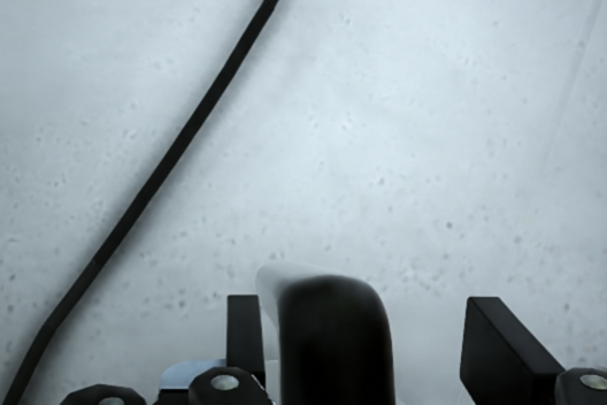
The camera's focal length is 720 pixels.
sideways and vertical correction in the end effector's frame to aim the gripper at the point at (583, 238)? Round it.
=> right: 0.14 m, then down: 0.04 m
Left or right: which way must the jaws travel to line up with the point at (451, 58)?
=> right
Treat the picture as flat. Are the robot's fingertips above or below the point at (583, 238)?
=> below
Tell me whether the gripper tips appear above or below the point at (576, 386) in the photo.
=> above
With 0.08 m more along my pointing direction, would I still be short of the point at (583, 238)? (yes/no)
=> yes
